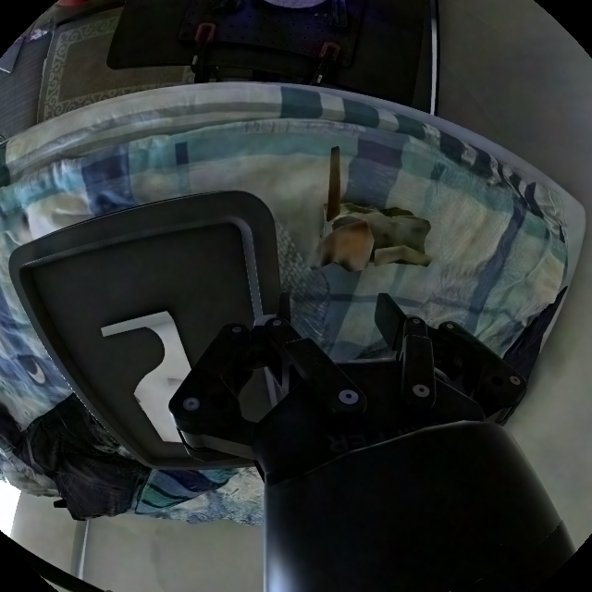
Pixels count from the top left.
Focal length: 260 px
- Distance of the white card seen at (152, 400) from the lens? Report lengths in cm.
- About 24.2 cm from the camera.
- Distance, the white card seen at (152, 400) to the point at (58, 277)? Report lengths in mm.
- Straight line: 161 mm.
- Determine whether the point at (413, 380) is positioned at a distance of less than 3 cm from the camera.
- No.
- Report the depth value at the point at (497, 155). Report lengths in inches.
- Somewhere near 11.6 in.
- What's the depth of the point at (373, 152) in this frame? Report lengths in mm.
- Its depth is about 248 mm.
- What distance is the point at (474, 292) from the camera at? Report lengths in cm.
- 38.4 cm from the camera.
